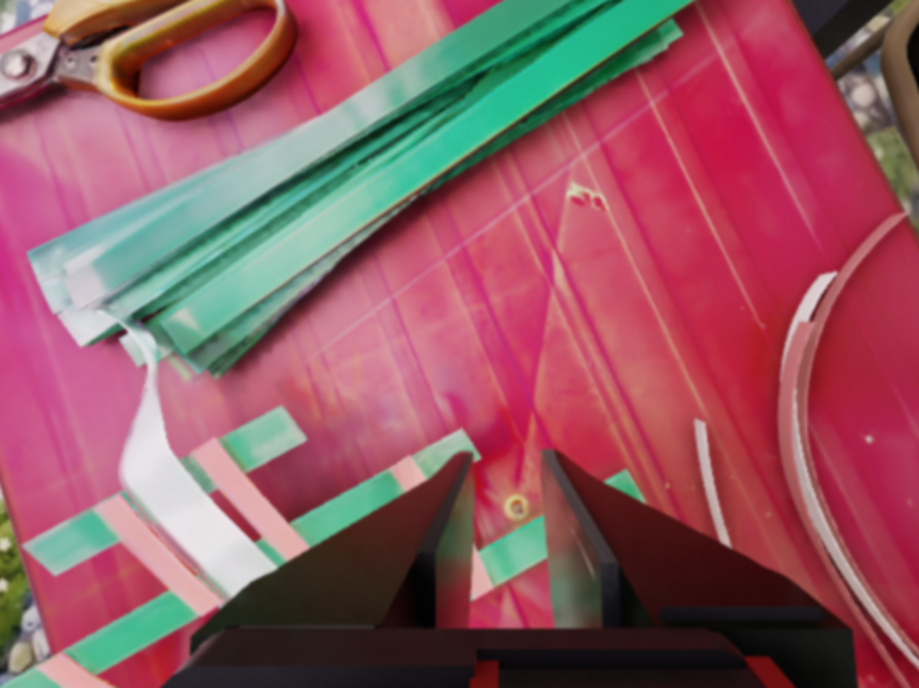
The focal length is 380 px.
1. Could you work out how far sideways the hand has to go to line up with the green strip near (579,9)?
Right 3.2 centimetres.
2. Could you work out how far sideways the hand has to go to line up with pixel (323,456)?
Left 8.5 centimetres.
3. how far till the fingertips are even with the green strip near (579,9)
3.0 centimetres.
4. How far forward, along the gripper's axis, is pixel (323,456) from the tips of the jaws?
5.9 centimetres.
5. in gripper frame, up/down to the green strip near (579,9)?
Up 19.4 centimetres.
